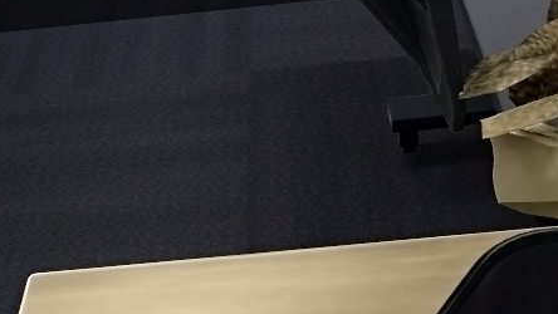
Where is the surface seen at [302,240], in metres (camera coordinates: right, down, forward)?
(0.039, 0.139, 1.867)

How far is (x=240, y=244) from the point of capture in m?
1.88

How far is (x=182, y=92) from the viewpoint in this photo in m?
2.29

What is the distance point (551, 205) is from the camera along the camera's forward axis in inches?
13.51

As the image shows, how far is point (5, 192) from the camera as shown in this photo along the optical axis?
6.802 ft

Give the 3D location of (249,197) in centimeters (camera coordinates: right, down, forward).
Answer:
(-5.2, 7.2, 197.8)

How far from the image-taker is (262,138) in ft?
6.96

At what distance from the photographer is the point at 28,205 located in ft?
6.67

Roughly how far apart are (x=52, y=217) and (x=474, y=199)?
0.74m

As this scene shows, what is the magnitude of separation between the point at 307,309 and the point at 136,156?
1522mm

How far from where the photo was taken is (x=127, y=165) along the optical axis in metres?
2.10

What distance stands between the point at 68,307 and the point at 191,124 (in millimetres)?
1542

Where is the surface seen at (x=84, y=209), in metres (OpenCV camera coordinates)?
(-0.346, 0.093, 2.005)

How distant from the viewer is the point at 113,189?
6.708 feet

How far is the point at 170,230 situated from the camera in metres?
1.93

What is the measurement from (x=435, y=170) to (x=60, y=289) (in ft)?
4.52
